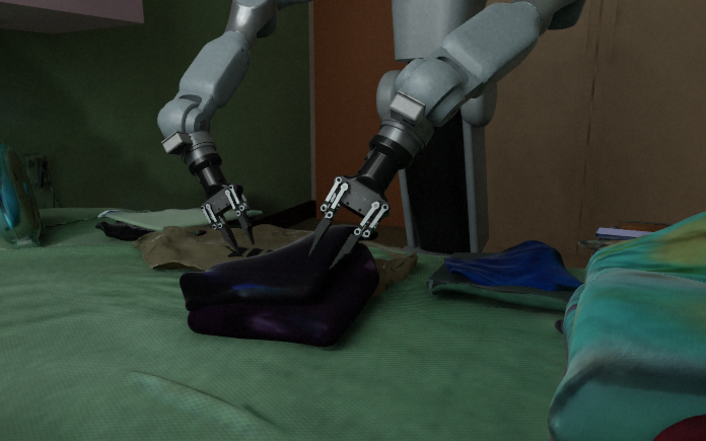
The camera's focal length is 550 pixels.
The point at (395, 18): how much farther than the point at (537, 244) in millimetres?
182 millimeters
Please report the distance between the lens and the point at (482, 293). Report lengths in millimetres.
882 millimeters
What's the distance from my viewpoint to the point at (165, 212) in millimetres?
1488 millimeters
